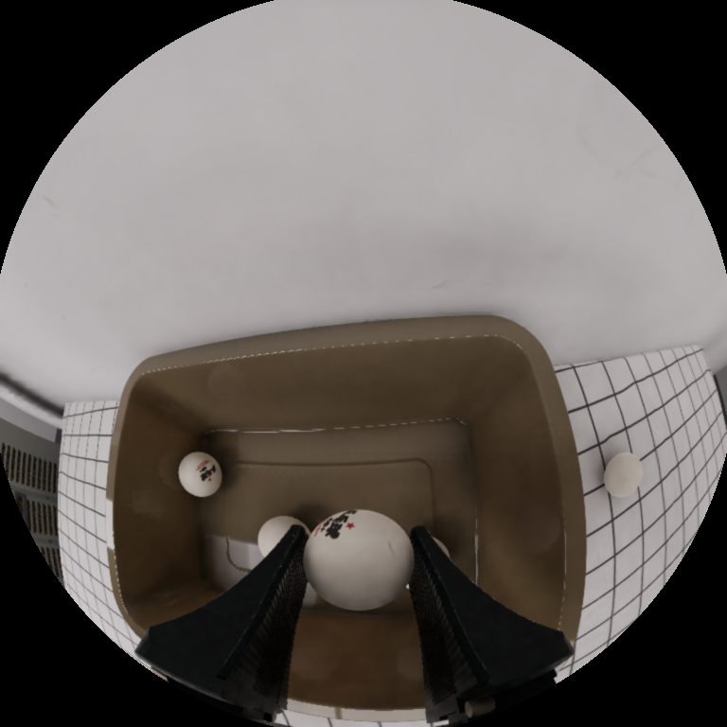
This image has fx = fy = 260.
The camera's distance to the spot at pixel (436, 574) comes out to 54 mm.
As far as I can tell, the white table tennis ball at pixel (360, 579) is 56 mm from the camera.
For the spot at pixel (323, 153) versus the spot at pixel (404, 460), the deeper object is the spot at pixel (404, 460).
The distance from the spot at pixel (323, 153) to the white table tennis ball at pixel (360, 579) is 129 mm.
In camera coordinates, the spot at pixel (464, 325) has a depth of 132 mm.
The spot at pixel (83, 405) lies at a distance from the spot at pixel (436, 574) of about 569 mm.
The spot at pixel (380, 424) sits 199 mm from the camera.
